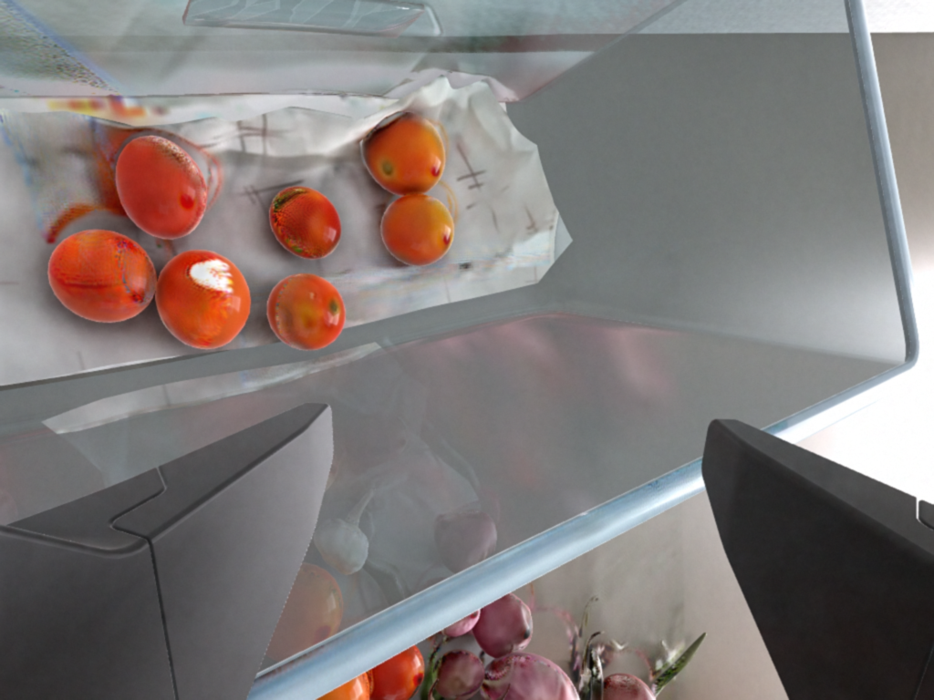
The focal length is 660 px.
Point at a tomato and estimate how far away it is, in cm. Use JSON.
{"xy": [207, 315], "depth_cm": 34.6}
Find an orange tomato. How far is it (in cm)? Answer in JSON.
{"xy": [313, 321], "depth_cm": 38.2}
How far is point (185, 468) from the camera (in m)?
0.08
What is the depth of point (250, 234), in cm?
40.9
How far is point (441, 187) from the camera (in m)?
0.49
